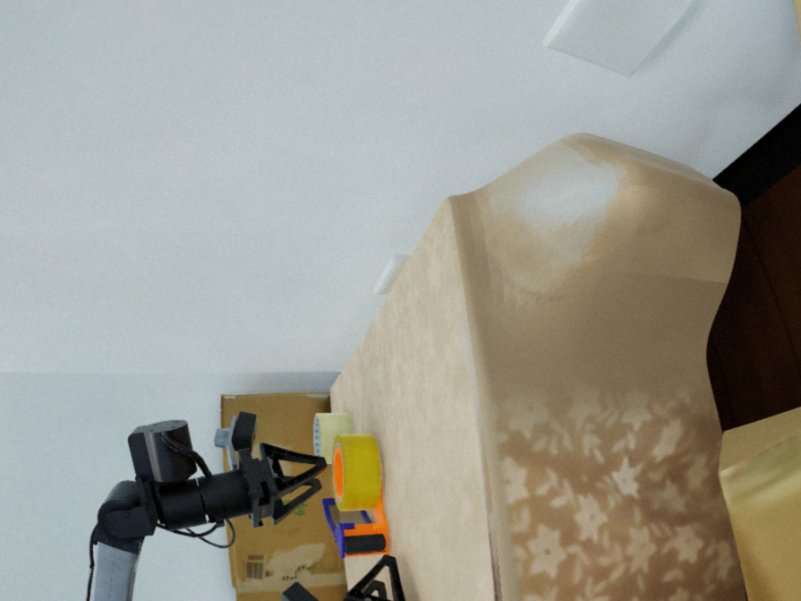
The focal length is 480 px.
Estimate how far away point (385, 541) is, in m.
0.54
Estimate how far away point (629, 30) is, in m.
0.28
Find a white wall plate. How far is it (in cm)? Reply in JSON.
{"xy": [600, 21], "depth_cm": 27.1}
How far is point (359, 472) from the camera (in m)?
0.56
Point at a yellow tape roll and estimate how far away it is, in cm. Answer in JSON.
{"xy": [359, 456], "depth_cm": 57.4}
